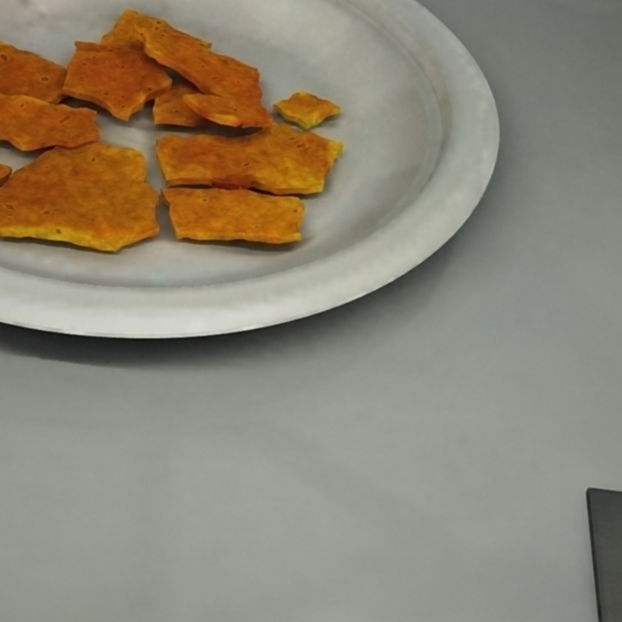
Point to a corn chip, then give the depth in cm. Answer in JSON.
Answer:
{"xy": [106, 88], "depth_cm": 29.2}

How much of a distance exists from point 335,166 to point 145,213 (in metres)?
0.046

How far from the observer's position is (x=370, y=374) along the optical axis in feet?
0.808

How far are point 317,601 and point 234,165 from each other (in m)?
0.104

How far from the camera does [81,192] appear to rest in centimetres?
26.7

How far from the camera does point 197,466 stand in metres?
0.226

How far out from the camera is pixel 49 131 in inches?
11.02

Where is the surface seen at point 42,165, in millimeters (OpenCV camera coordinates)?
(-54, -29, 273)

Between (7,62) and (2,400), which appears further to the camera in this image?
(7,62)

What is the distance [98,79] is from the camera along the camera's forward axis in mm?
294

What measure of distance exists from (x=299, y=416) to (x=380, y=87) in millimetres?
95

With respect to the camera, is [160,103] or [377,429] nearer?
[377,429]

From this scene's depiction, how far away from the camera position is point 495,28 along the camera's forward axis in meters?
0.345

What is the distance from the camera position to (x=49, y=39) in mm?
314

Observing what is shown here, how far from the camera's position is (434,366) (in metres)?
0.250

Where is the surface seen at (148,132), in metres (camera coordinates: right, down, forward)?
(-0.035, -0.038, 0.291)

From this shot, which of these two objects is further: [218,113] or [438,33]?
[438,33]
